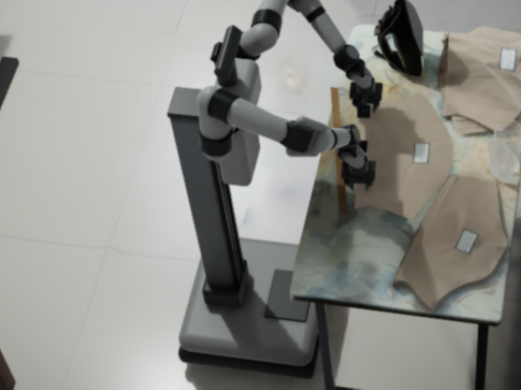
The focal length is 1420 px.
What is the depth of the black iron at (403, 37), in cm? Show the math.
Actual size ≈ 14.7 cm
Edge pixels: (376, 37), (422, 37)
Apparent size = 422 - 376 = 46 px
Distance from the camera = focal length · actual size / apparent size = 1420 · 14.7 / 46 = 453.8 cm
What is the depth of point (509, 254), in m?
4.214
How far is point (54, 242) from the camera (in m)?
5.456
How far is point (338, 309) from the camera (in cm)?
519.7
